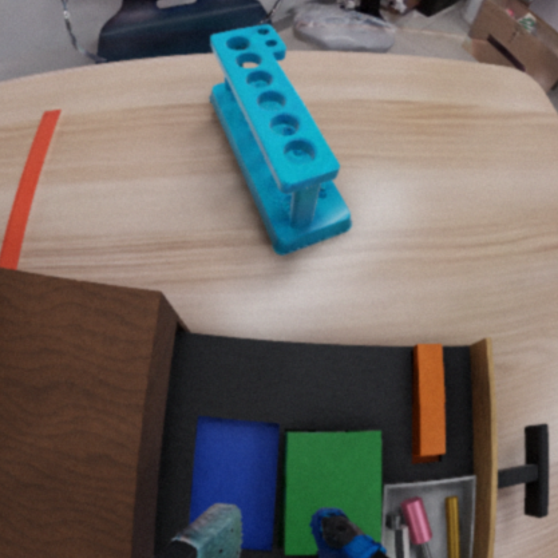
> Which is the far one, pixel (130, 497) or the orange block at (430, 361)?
the orange block at (430, 361)
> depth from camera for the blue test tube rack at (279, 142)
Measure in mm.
about 215 mm
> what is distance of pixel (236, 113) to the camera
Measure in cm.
about 29.5 cm
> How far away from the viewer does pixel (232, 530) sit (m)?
about 0.098 m
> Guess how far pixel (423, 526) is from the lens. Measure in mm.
about 187 mm
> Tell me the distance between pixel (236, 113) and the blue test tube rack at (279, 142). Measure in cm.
about 10.3 cm
